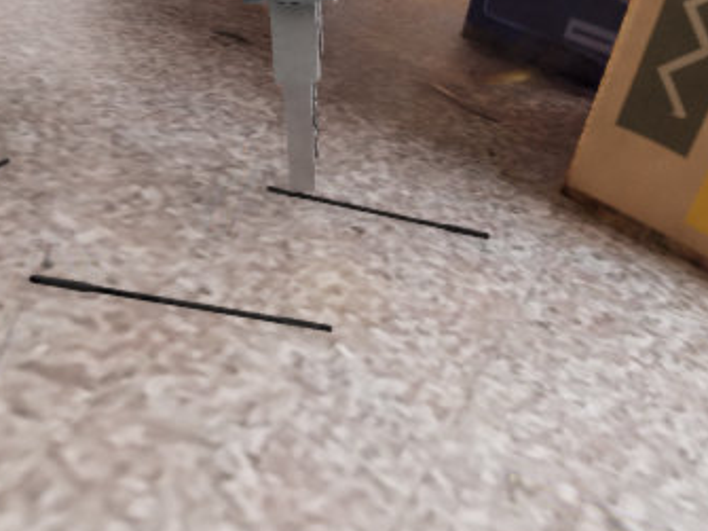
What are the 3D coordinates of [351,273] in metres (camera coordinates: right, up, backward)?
(-0.001, -0.004, -0.361)

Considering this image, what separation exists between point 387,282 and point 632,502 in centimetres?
13.4

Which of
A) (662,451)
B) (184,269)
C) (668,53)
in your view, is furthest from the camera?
(668,53)

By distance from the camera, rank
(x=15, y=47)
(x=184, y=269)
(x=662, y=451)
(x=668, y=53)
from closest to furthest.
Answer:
(x=662, y=451)
(x=184, y=269)
(x=668, y=53)
(x=15, y=47)

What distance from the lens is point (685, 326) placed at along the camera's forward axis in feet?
1.289

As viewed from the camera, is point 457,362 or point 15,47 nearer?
point 457,362

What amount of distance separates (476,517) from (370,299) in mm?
114

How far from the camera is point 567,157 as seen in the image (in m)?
0.555

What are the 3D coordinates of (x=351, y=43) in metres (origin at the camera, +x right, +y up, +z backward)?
(-0.002, 0.189, -0.673)

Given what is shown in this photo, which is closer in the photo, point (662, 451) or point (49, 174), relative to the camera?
point (662, 451)

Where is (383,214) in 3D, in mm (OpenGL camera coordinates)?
(15, 26, -414)

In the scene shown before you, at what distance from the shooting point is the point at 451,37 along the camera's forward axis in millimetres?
768

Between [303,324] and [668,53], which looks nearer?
[303,324]

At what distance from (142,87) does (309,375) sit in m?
0.269

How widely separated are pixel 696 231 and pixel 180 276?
0.283 metres

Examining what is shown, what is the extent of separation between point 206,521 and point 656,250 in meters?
0.321

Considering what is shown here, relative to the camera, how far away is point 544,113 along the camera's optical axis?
2.061 feet

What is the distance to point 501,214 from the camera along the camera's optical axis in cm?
45.1

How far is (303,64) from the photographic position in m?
0.345

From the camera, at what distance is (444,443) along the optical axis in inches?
11.13

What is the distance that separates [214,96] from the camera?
502 mm

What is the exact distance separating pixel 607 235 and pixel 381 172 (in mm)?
132

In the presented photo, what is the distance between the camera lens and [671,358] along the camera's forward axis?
0.365 metres
